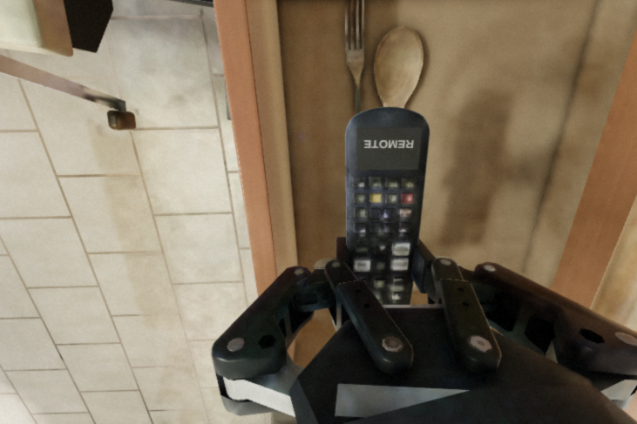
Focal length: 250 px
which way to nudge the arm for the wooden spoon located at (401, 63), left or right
Going by the photo, right.
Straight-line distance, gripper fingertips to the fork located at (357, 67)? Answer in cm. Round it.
Approximately 22 cm.
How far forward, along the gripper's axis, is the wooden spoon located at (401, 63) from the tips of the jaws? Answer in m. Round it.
I'd say 0.17 m.
